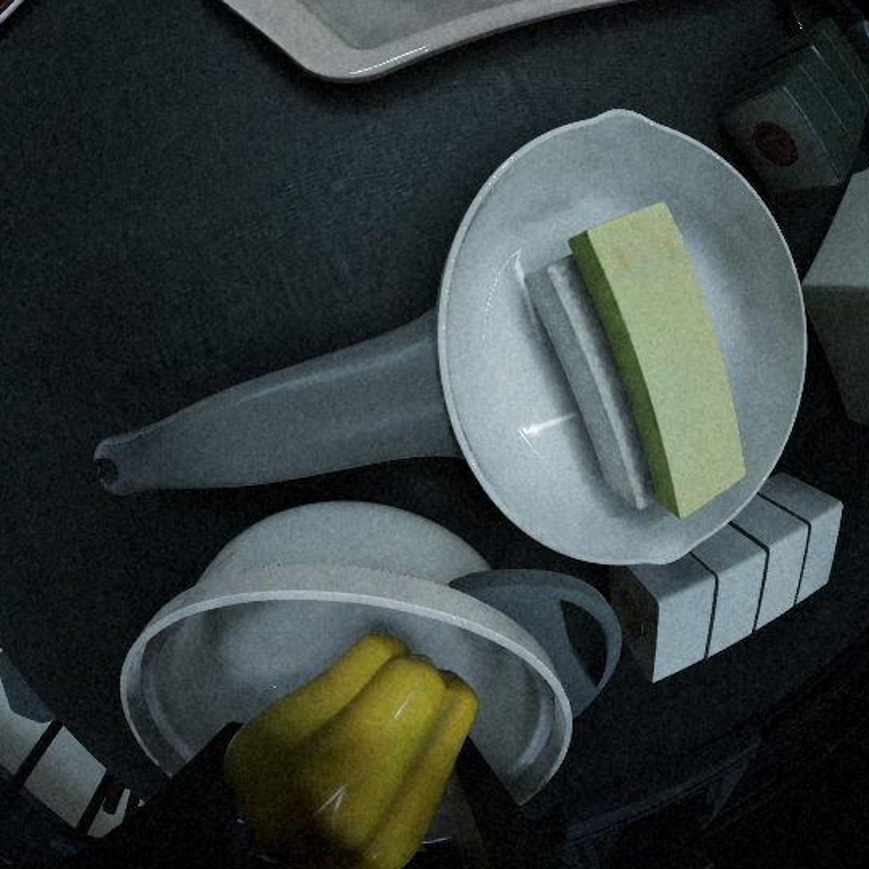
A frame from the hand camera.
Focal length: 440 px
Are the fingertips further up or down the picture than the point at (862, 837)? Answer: up
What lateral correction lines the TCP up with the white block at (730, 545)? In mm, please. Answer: right: 122 millimetres
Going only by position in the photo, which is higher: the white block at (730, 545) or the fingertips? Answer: the white block at (730, 545)
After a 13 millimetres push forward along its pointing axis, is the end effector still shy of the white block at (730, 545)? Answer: yes
